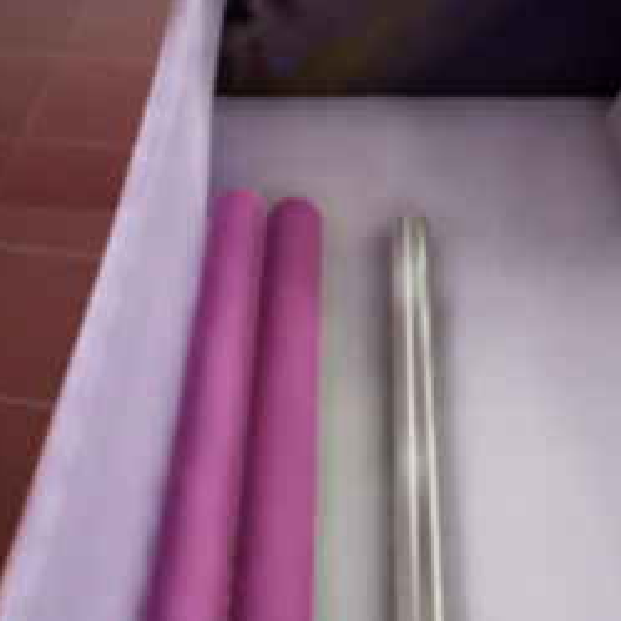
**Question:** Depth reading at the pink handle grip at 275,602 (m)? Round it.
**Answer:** 0.07

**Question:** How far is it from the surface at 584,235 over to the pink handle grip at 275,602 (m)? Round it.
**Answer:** 0.11

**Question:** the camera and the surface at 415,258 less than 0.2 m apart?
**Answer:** yep

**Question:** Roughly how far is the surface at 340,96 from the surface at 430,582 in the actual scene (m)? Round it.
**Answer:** 0.14

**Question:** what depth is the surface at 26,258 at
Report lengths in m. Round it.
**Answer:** 1.09

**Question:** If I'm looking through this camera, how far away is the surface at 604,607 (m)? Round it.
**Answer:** 0.09

